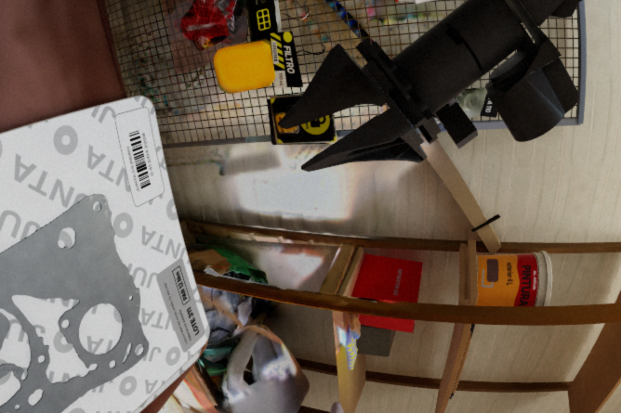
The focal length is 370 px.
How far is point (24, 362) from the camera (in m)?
0.174
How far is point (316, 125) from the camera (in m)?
0.938
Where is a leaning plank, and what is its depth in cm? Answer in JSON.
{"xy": [474, 212], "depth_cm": 92.2}
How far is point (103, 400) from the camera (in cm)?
22.3
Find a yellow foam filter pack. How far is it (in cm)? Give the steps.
Position in the image: (274, 58)
Endpoints: (255, 40), (259, 87)
Apparent size = sqrt((259 - 255)^2 + (87 - 40)^2) = 47 px
True size ≈ 12.6 cm
Distance from the camera = focal length * true size / apparent size = 370 * 12.6 / 47 = 99.2 cm
